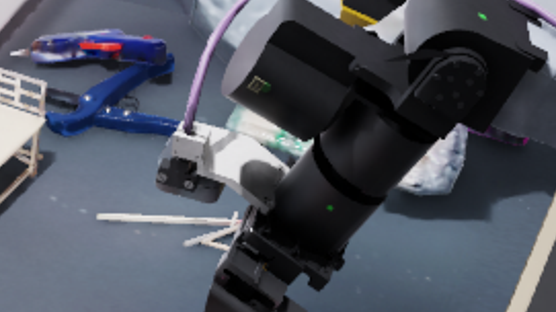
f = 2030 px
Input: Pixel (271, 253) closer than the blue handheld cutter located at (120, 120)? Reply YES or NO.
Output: YES
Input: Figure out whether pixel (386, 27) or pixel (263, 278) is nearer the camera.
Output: pixel (263, 278)
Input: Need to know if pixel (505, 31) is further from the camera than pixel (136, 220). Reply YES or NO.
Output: NO
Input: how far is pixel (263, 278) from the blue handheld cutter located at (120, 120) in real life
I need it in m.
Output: 0.86 metres
